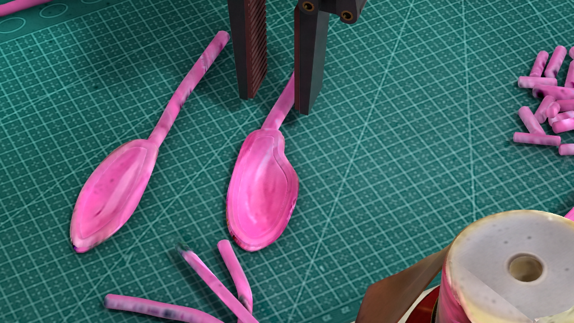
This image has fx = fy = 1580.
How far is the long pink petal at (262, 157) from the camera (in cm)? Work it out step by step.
Actual size ≈ 2.9 cm
Edges: (239, 151), (293, 167)
Size in pixels = √((293 - 239)² + (167 - 151)²) = 56 px
Depth = focal length × actual size / size in pixels = 1580 × 2.9 / 56 = 81.8 cm
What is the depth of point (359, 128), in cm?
83.2
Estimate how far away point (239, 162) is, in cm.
80.2
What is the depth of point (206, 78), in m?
0.86
